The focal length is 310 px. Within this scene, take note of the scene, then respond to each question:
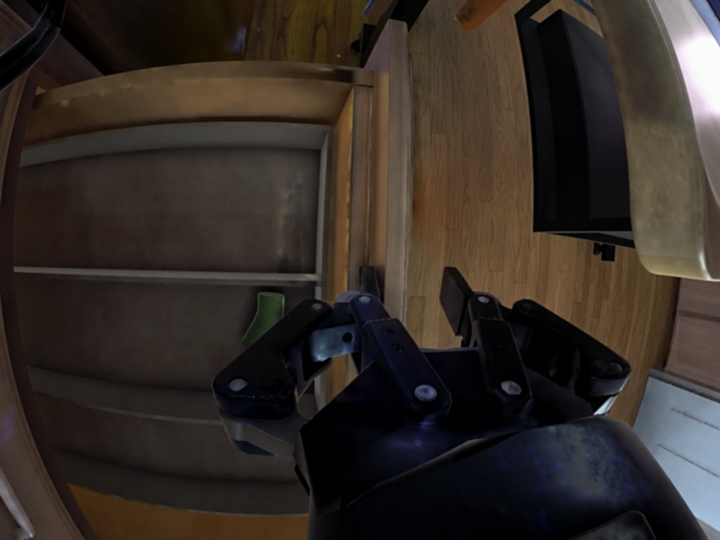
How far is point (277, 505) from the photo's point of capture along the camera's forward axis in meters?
0.239

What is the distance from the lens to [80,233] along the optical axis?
0.213 m

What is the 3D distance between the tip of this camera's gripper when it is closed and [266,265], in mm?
139

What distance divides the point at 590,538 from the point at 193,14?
0.506 m

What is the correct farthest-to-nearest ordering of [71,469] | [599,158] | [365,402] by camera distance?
[599,158] > [71,469] > [365,402]

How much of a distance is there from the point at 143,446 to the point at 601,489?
374 mm

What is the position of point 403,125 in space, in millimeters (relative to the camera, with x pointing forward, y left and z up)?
(143, -21, 72)

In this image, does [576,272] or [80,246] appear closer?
[80,246]

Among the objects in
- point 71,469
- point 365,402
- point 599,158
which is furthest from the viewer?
point 599,158

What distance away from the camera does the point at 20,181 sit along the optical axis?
0.185m

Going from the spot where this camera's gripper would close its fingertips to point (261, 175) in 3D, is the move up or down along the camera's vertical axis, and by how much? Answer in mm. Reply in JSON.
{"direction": "up", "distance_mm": 86}

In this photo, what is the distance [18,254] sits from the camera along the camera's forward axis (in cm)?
19.2

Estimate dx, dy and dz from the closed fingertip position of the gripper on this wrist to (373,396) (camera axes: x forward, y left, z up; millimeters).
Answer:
(-91, 22, -27)

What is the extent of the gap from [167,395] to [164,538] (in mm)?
175

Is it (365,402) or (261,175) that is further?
(261,175)

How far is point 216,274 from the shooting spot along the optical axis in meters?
0.229

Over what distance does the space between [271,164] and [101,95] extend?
15.2 centimetres

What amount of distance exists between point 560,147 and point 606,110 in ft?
0.478

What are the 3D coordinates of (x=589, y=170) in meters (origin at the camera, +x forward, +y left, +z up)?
(0.433, -0.407, 0.176)

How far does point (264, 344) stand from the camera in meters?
0.092

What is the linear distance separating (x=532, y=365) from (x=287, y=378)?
0.100m

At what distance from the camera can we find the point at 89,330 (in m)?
0.222

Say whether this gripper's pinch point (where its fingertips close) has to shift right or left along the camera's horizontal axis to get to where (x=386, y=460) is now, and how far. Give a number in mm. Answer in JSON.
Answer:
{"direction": "left", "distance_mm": 20}

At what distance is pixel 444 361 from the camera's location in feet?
0.297

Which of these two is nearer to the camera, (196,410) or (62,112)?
(62,112)

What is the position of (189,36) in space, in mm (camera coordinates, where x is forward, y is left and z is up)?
(286, 223, 305)

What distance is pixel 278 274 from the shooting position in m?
0.250
